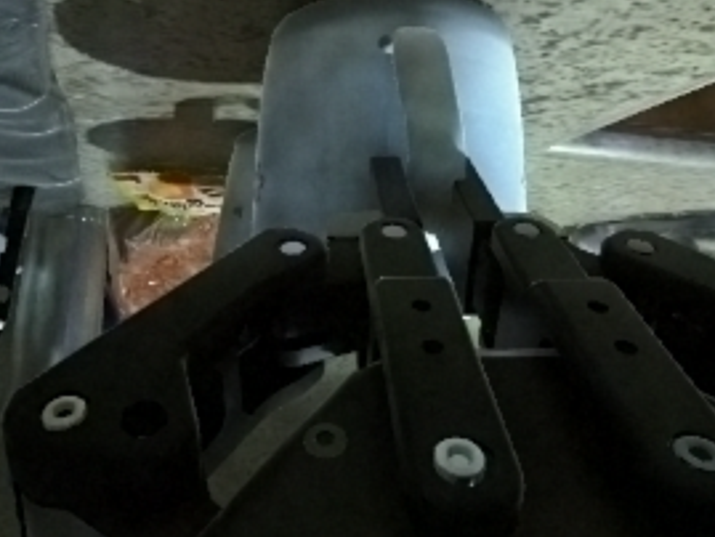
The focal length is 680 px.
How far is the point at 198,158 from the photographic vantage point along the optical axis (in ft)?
1.368

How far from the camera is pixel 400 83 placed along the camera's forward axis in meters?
0.154

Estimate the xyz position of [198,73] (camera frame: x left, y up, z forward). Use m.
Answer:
(0.066, 0.081, 0.266)

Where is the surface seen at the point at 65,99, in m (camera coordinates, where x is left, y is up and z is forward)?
(0.133, 0.078, 0.295)

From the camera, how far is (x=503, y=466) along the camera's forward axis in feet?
0.245

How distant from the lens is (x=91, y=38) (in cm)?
23.1

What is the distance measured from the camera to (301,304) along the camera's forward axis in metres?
0.119

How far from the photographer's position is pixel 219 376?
0.345 ft

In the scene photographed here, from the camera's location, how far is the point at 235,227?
1.105 feet

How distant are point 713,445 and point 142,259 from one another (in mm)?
604

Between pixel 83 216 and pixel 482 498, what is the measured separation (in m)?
0.579

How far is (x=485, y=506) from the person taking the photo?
7.1 centimetres

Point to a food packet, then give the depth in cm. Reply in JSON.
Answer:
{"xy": [150, 184], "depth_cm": 44.5}
